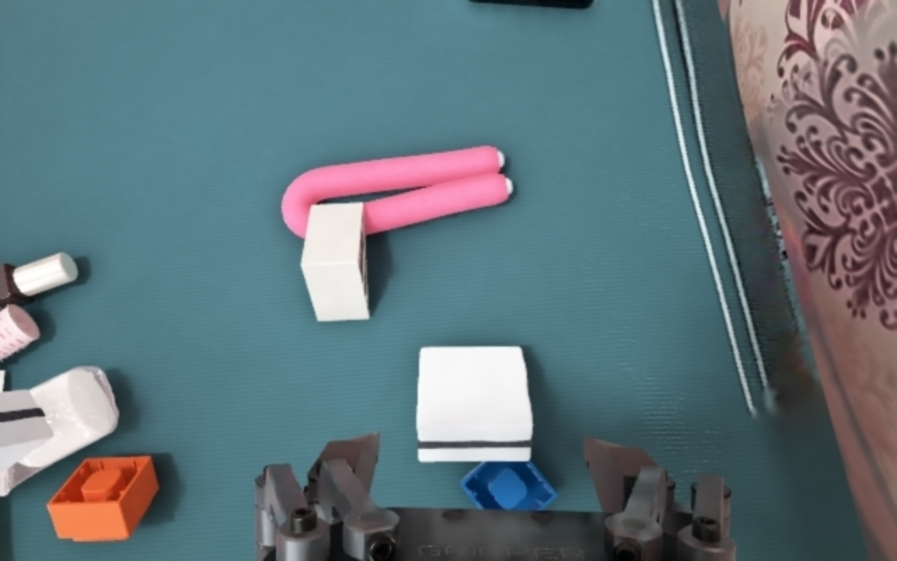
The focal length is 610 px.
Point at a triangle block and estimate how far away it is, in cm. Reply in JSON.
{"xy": [331, 284], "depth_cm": 30.0}
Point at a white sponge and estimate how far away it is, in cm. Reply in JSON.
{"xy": [467, 390], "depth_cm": 27.5}
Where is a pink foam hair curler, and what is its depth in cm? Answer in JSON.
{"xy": [470, 176], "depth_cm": 33.0}
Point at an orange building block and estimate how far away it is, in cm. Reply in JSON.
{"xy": [81, 516], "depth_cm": 26.8}
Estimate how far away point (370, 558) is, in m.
0.11
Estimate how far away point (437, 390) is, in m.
0.28
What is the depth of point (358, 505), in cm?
12.7
